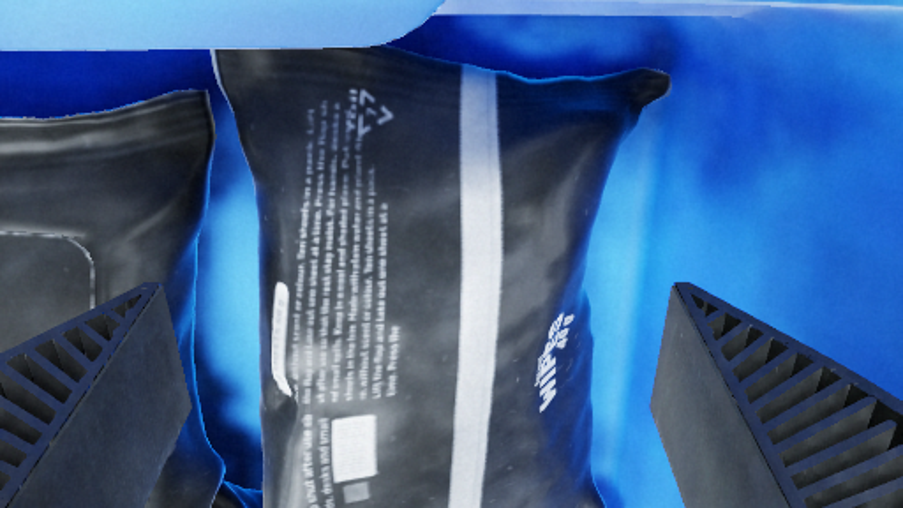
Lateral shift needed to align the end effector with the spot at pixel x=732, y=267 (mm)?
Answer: 60 mm right
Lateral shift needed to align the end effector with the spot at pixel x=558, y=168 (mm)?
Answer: 25 mm right
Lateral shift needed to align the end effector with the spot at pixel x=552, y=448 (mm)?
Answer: 29 mm right
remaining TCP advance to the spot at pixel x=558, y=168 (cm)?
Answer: About 1.5 cm
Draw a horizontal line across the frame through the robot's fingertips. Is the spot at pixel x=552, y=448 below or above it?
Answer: Below
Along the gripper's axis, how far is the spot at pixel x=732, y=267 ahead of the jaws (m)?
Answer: About 0.011 m
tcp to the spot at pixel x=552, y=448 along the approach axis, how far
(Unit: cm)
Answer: About 1.2 cm
